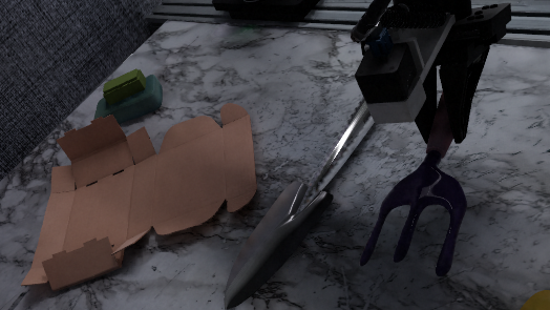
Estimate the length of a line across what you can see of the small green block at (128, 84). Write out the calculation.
True size: about 7.0 cm
Edge pixels: (102, 96), (144, 77)
Apparent size = sqrt((144 - 102)^2 + (96 - 77)^2) = 46 px
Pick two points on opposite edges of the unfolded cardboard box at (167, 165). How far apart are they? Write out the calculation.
True size: about 31.8 cm
Edge pixels: (43, 222), (251, 128)
Apparent size = sqrt((251 - 43)^2 + (222 - 128)^2) = 228 px
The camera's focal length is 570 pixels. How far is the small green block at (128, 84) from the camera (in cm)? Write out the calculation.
Distance from the camera = focal length * true size / apparent size = 570 * 7.0 / 46 = 86.7 cm
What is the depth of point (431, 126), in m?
0.49
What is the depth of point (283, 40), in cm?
83.9
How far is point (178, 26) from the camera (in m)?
1.03
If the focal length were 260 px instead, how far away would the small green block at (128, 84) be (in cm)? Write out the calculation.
Distance from the camera = focal length * true size / apparent size = 260 * 7.0 / 46 = 39.6 cm
